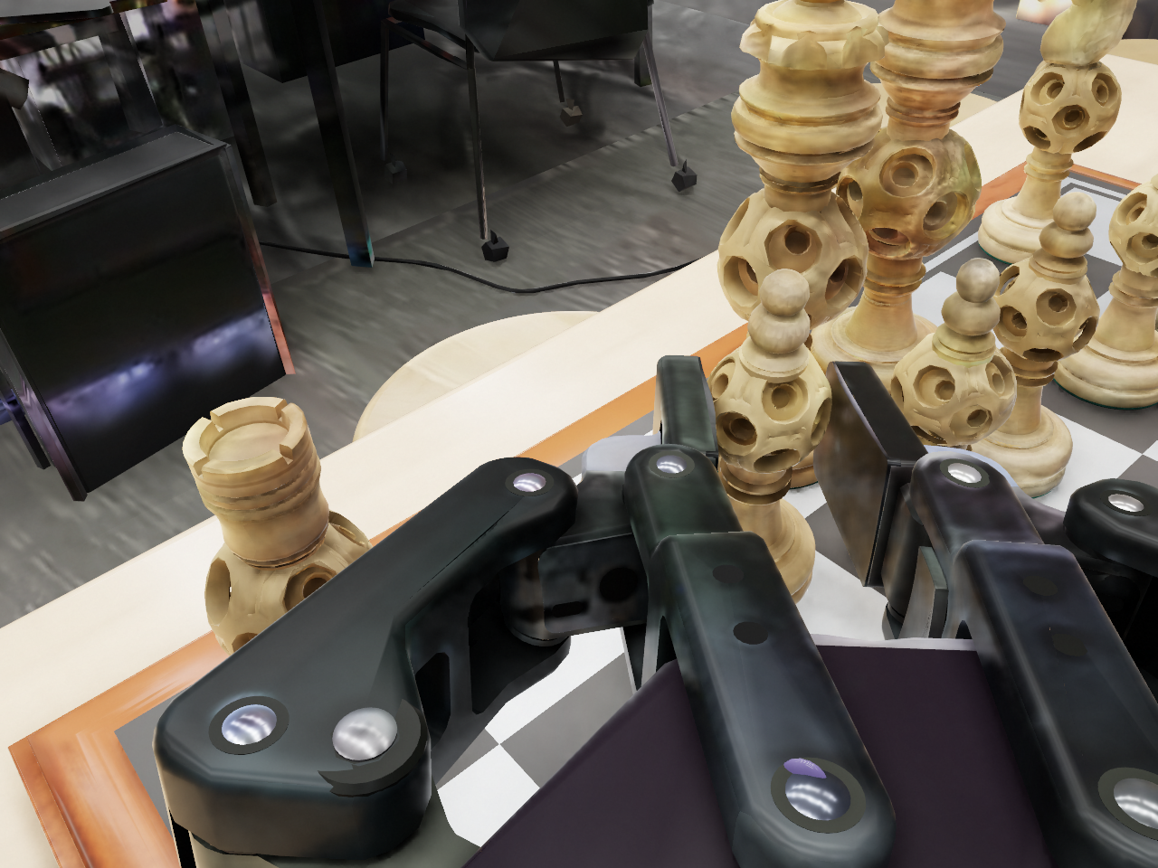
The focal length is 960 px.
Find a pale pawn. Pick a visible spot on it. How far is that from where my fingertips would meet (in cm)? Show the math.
Where the fingertips would meet: pixel (757, 410), depth ≈ 17.0 cm
Pale pawn: pixel (974, 394), depth ≈ 16.9 cm
Forward = object depth − fingertip depth = 16.9 − 17.0 = -0.1 cm
Right of the fingertips ≈ 3.8 cm
Down from the fingertips ≈ -0.3 cm
Total distance = √(forward² + right² + down²) = √((-0.1)² + 3.8² + (-0.3)²) = 3.8 cm
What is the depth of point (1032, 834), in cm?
7.7
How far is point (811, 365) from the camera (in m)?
0.155
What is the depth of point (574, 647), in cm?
19.1
